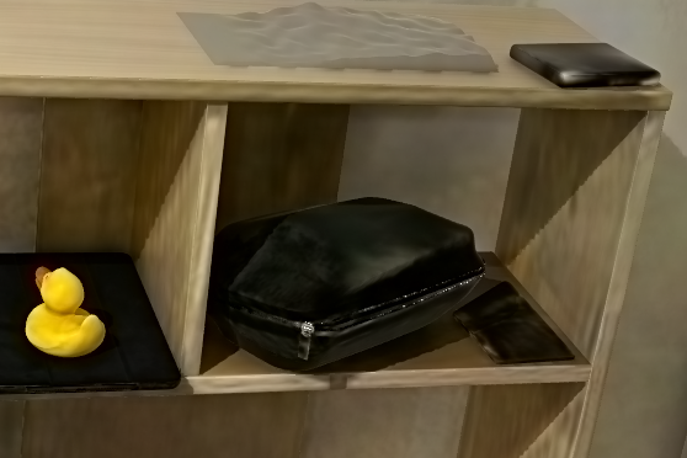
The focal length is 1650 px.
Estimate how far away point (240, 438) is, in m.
1.759
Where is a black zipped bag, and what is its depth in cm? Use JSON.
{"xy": [382, 262], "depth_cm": 144.9}
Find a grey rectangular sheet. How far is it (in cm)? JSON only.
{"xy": [333, 30], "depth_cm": 145.9}
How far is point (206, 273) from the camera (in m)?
1.404
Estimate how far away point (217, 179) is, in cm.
136.8
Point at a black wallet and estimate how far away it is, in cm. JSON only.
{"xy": [597, 64], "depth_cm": 144.3}
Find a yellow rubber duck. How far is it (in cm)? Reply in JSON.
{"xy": [75, 325], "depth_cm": 141.8}
